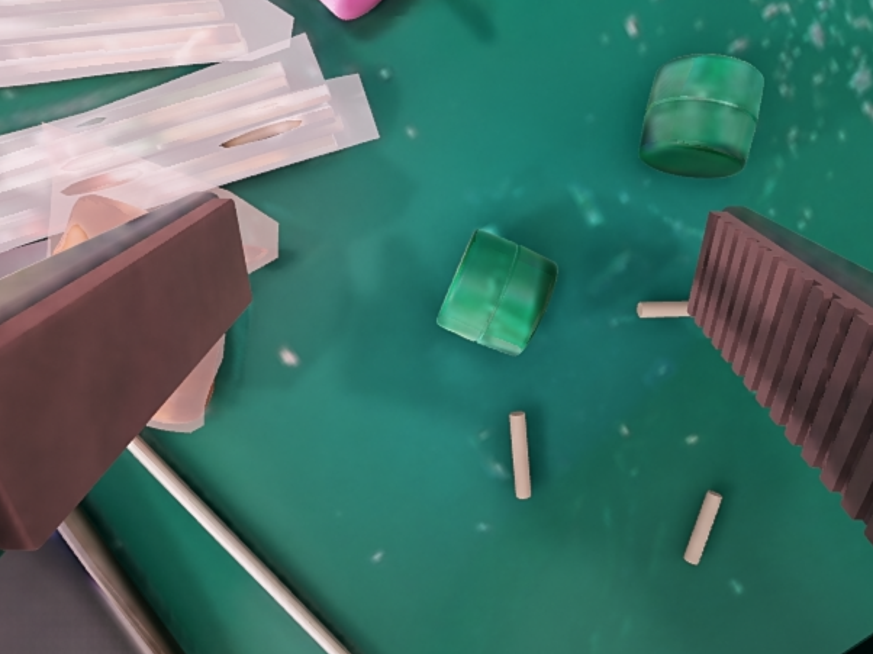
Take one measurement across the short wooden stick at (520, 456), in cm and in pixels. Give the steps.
Actual size ≈ 3.1 cm
Opposite edges: (517, 411), (523, 498)
Size in the image = √((523 − 517)² + (498 − 411)²) = 87 px
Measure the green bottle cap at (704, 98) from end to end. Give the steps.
Actual size ≈ 3.7 cm
Opposite edges: (689, 176), (713, 53)
Size in the image = √((713 − 689)² + (176 − 53)²) = 125 px
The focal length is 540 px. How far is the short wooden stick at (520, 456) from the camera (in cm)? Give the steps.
Depth = focal length × actual size ÷ size in the image = 540 × 3.1 ÷ 87 = 19.2 cm
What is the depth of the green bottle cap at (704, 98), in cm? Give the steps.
Depth = focal length × actual size ÷ size in the image = 540 × 3.7 ÷ 125 = 16.0 cm
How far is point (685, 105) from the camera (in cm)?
15.3
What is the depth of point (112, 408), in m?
0.061
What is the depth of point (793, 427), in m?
0.069
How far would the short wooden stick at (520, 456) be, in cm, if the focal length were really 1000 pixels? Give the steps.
Depth = focal length × actual size ÷ size in the image = 1000 × 3.1 ÷ 87 = 35.6 cm
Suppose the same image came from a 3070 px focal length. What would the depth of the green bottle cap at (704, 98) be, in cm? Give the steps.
Depth = focal length × actual size ÷ size in the image = 3070 × 3.7 ÷ 125 = 90.9 cm
